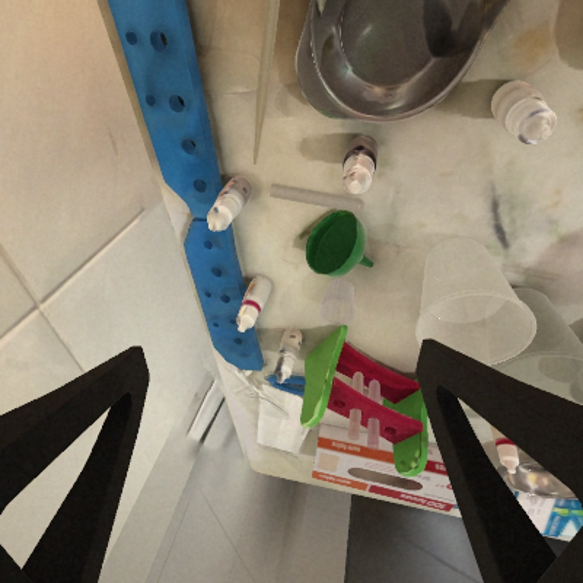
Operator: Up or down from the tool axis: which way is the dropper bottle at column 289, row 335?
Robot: Down
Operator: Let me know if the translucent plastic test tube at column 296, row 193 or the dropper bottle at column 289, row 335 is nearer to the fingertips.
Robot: The translucent plastic test tube
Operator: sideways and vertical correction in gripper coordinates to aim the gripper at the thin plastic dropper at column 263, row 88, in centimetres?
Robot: Left 0.9 cm and up 7.3 cm
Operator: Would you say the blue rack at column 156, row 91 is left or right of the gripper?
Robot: Left
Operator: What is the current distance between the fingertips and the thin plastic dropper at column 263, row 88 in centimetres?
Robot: 20.2 cm
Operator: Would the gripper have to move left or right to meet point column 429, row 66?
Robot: Right
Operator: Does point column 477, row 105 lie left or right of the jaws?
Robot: Right
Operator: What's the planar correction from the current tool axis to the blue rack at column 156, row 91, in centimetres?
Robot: Left 8.5 cm and up 7.1 cm
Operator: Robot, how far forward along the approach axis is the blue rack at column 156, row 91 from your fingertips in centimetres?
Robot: 20.1 cm
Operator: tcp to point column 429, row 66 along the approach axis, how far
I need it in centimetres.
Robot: 16.3 cm
